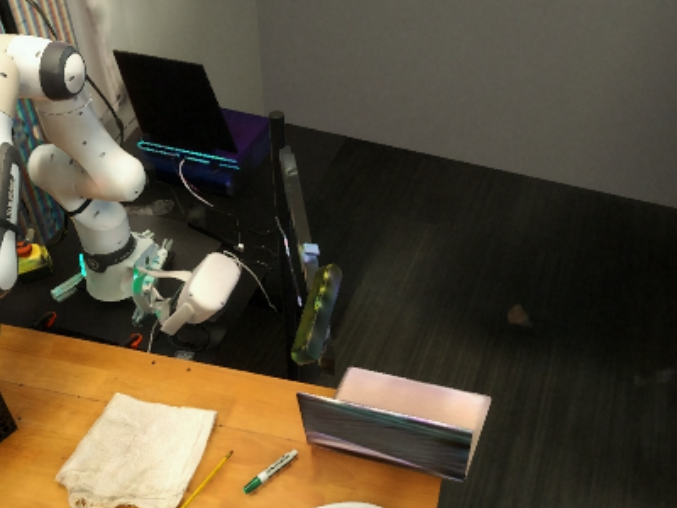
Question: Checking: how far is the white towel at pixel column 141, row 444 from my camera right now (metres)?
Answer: 1.42 m

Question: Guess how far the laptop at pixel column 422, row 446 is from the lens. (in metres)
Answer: 1.29 m

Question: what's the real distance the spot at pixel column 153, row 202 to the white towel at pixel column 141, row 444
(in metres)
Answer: 0.95 m

